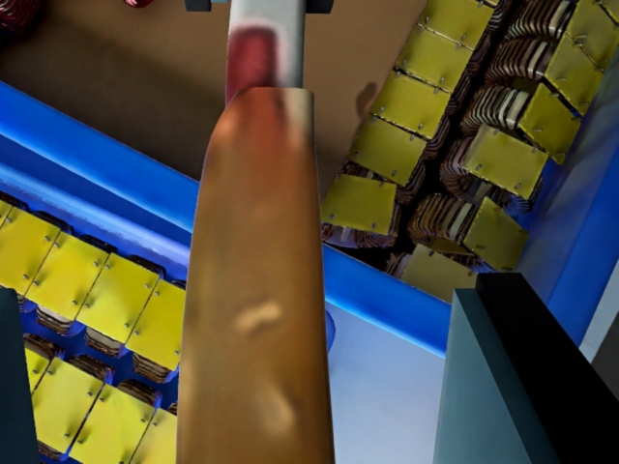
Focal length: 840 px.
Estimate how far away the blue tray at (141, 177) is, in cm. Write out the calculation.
Physical span: about 1.4 cm
Edge pixels: (23, 145), (45, 103)
Span in pixels = sqrt((45 - 23)^2 + (145 - 103)^2) = 47 px
Depth = focal length * physical span / span in pixels = 840 * 1.4 / 47 = 25.0 cm
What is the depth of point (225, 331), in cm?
12.1
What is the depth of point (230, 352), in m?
0.120
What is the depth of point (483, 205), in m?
0.275
